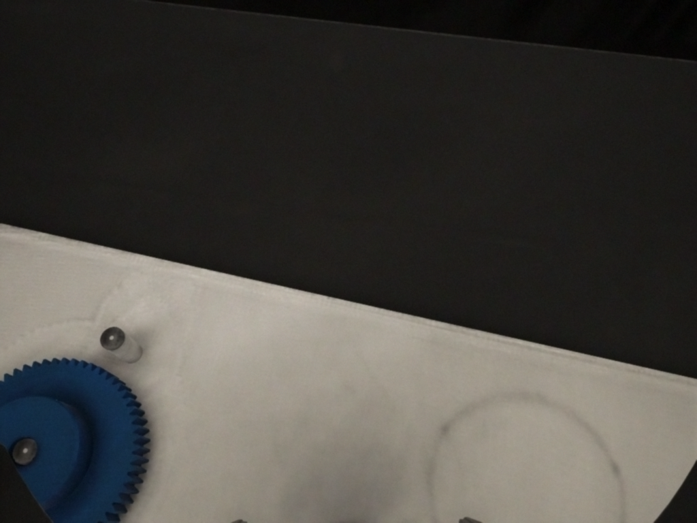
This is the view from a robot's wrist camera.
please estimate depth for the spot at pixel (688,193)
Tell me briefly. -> About 23.1 cm from the camera.
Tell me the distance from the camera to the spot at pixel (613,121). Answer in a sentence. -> The spot at pixel (613,121) sits about 24.7 cm away.
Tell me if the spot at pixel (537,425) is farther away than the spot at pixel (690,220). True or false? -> False.
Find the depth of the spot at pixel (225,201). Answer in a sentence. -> It's 23.0 cm away.
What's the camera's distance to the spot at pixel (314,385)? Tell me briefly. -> 19.2 cm from the camera.
